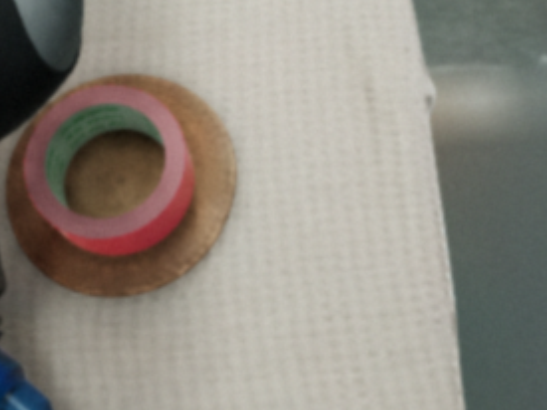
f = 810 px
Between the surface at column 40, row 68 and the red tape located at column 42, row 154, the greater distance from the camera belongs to the red tape located at column 42, row 154.
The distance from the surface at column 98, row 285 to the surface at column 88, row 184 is 0.069 m.
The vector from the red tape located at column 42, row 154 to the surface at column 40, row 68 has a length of 0.277 m.
